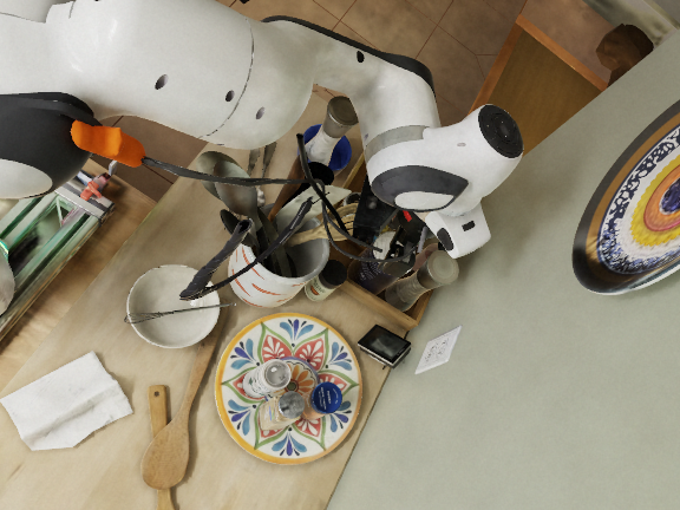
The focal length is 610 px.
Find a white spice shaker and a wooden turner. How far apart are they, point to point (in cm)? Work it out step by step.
White spice shaker: pixel (254, 385), depth ≈ 100.3 cm
Wooden turner: pixel (159, 407), depth ≈ 98.9 cm
Offset across the image ≈ 15.4 cm
Depth offset = 100.3 - 98.9 = 1.4 cm
Distance = √(offset across the image² + depth offset²) = √(15.4² + 1.4²) = 15.5 cm
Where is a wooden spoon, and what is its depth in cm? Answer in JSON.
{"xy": [161, 468], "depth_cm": 95.6}
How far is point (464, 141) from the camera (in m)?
0.67
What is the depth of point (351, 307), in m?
1.21
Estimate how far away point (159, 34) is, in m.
0.43
